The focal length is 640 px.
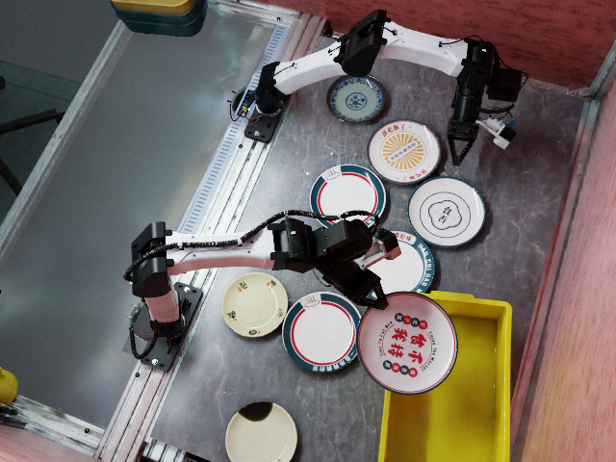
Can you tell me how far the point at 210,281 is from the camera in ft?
4.94

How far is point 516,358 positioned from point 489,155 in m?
0.49

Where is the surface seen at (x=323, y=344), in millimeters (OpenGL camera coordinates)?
(35, -249, -1420)

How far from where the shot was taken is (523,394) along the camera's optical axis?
4.465ft

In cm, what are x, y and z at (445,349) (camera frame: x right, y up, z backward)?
(26.3, -22.8, -123.7)

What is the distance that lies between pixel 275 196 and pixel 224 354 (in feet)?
1.31

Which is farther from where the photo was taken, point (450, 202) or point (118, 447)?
point (450, 202)

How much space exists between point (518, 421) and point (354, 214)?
608 millimetres

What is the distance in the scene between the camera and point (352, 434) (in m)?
1.35

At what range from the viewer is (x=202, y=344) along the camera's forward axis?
4.763ft

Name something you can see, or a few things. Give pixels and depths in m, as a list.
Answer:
- white plate (416,356): 1.234 m
- teal tub (175,31): 1.747 m
- blue patterned plate (369,96): 1.651 m
- cream plate (273,426): 1.364 m

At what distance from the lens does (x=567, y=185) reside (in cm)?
152.9

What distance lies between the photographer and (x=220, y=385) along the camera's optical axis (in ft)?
4.64

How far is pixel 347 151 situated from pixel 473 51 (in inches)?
15.84

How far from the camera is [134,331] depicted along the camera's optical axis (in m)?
1.48

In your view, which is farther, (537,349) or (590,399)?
(537,349)

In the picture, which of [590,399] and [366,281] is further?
[366,281]

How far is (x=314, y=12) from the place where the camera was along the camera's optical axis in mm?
1756
